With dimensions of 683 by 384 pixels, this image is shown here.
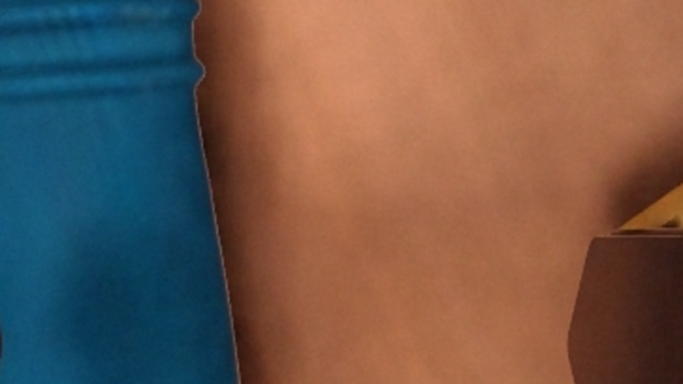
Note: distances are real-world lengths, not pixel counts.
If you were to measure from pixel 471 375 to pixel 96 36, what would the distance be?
50 millimetres

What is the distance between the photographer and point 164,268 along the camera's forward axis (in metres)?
0.103

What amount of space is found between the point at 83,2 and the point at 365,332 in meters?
0.043

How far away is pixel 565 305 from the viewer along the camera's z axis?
0.124 meters

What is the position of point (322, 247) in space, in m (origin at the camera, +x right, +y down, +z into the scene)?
(-0.002, 0.005, 0.121)

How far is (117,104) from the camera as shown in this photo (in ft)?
0.338

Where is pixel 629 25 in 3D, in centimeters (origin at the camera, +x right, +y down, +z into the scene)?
(2.8, -1.6, 12.3)

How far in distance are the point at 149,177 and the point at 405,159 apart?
2.9 centimetres

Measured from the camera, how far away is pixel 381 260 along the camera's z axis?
4.79 inches

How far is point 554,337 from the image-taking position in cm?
12.4

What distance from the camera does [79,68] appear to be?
0.337 feet

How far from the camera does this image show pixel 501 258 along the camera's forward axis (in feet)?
0.403

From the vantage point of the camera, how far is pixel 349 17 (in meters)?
0.120

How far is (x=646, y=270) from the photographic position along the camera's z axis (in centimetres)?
7.6

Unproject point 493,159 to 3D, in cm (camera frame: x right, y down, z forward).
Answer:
(1.5, -0.3, 12.2)

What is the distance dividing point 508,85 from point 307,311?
0.029 meters
